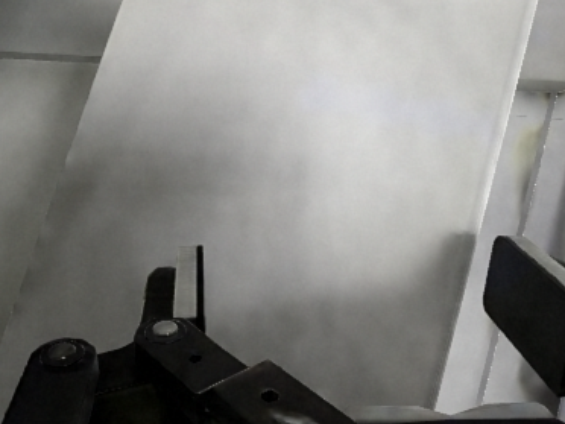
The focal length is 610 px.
**I'd like the distance from the camera to the point at (389, 281). Use centimeters.**
17.9

**camera to the point at (146, 245) distance pls
Use centimeters.**
21.3

**please estimate depth for the point at (161, 348)
Use centimeters.**
10.6

**Does the point at (304, 297) lie farther from the camera than the point at (146, 50)?**
no

**Give me the range from the camera to the point at (81, 322). Use centimeters.**
21.4

**Say the depth of the point at (154, 8). Use centimeters.**
24.5

